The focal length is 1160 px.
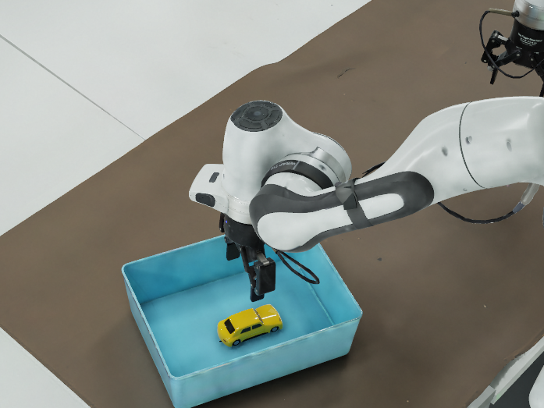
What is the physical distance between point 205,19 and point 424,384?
1013 millimetres

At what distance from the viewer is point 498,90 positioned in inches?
94.31

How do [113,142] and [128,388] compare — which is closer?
[128,388]

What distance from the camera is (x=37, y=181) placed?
6.970 ft

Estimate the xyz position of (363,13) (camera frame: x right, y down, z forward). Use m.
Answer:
(0.201, -0.418, 2.542)

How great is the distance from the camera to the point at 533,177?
1.410 m

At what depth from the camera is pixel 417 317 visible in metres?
1.949

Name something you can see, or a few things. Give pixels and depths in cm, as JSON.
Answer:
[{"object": "yellow toy car", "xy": [265, 321], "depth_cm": 188.9}]

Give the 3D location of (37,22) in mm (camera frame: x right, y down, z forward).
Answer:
(-498, -385, 2445)

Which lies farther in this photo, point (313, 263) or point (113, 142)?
point (113, 142)

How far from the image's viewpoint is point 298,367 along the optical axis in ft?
6.054

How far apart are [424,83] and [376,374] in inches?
29.76

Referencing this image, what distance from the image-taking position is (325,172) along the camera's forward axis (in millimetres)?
1551

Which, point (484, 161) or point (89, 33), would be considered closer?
point (484, 161)

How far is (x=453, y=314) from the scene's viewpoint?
1.968 metres

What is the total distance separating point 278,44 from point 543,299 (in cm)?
80.6

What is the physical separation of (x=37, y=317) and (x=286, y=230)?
23.22 inches

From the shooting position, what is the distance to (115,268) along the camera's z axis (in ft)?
6.521
